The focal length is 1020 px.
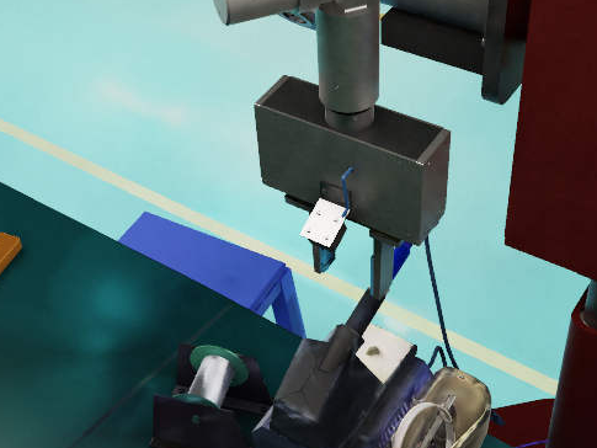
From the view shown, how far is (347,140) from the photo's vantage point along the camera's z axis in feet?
2.429

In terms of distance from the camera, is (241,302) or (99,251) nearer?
(99,251)

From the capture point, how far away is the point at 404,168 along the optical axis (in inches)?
28.57

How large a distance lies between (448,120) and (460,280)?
538 mm

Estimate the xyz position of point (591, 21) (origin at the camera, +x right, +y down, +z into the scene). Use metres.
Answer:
(0.204, -0.141, 0.721)

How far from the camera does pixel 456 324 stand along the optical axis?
2.074 m

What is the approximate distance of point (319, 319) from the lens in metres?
2.101

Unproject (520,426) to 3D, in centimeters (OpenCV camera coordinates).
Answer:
(32.2, 29.4, 150.4)

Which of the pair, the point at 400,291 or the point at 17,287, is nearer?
the point at 17,287

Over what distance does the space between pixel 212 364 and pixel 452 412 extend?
24.0 cm

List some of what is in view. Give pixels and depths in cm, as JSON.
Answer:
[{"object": "black soldering iron stand", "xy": [329, 373], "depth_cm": 90.0}, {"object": "white ring", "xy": [414, 410], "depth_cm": 94.0}]

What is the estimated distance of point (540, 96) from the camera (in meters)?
0.786

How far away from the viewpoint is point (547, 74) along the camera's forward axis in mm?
770

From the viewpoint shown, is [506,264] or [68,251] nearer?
[68,251]

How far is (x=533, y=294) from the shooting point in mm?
2120

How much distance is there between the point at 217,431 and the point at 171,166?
5.006 ft

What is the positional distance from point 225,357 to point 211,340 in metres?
0.119

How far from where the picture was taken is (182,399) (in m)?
0.990
